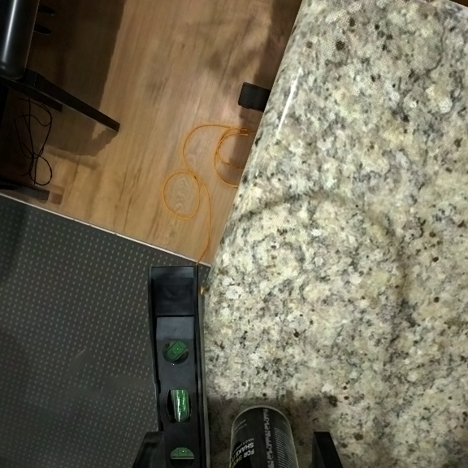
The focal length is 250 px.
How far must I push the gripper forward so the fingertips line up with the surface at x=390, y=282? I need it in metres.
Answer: 0.090 metres
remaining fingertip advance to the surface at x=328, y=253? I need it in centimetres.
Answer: 9.2 centimetres
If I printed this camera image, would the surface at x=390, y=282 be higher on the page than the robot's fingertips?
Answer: yes
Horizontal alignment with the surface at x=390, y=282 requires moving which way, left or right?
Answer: right
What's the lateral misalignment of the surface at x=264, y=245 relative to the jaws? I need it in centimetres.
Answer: right by 2.0 centimetres
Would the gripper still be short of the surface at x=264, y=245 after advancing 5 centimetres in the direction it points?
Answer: yes
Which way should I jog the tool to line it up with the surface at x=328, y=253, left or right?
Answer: right
